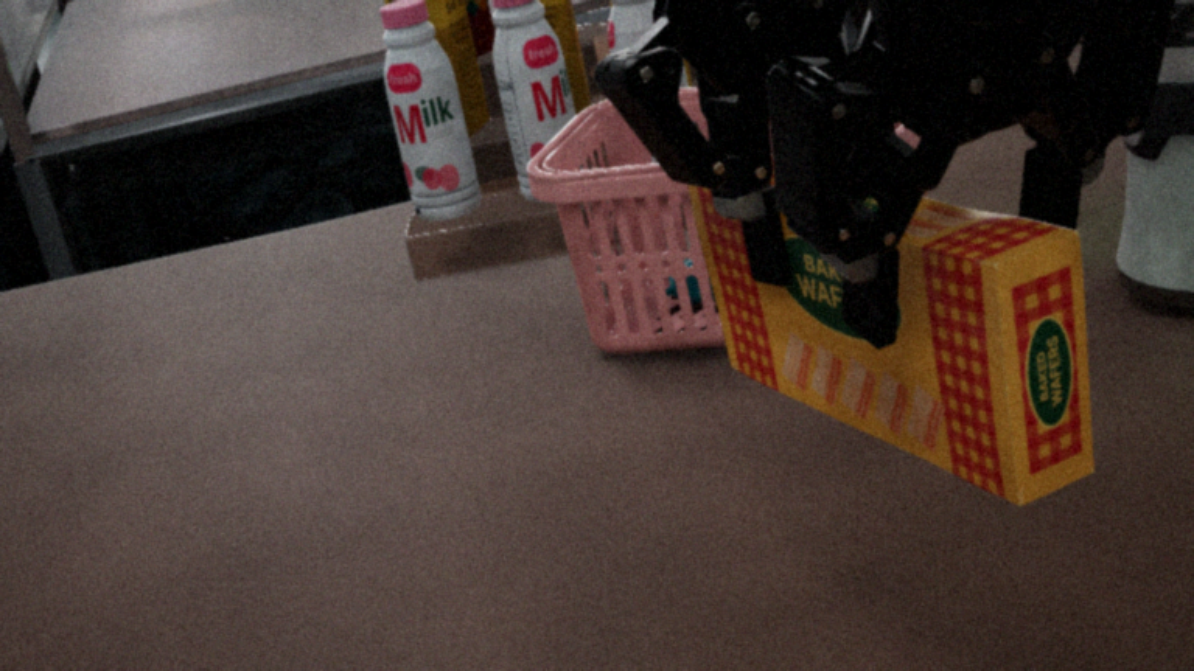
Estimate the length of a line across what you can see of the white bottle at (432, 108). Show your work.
Real size: about 6.0 cm
Edge pixels: (392, 117), (460, 102)
Apparent size = sqrt((460 - 392)^2 + (117 - 102)^2) = 70 px
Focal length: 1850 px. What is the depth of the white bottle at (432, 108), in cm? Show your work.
Depth = focal length * real size / apparent size = 1850 * 6.0 / 70 = 158.6 cm
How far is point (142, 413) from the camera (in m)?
1.46
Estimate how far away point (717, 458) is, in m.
1.18
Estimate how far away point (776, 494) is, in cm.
112.0
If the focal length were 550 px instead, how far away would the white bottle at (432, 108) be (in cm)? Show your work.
Depth = focal length * real size / apparent size = 550 * 6.0 / 70 = 47.1 cm
